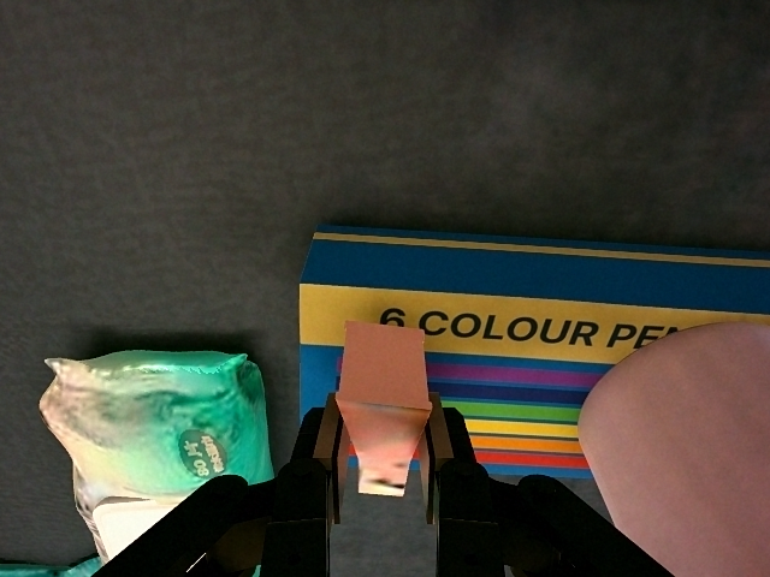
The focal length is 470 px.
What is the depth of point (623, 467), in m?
0.161
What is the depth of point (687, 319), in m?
0.171
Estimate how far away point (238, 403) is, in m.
0.224
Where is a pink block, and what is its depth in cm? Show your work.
Location: (381, 364)
Endpoints: (338, 404), (429, 415)
Apparent size = √((429 - 338)² + (415 - 404)²) = 92 px
Actual size ≈ 2.5 cm
Distance = focal length · actual size / apparent size = 470 · 2.5 / 92 = 12.8 cm
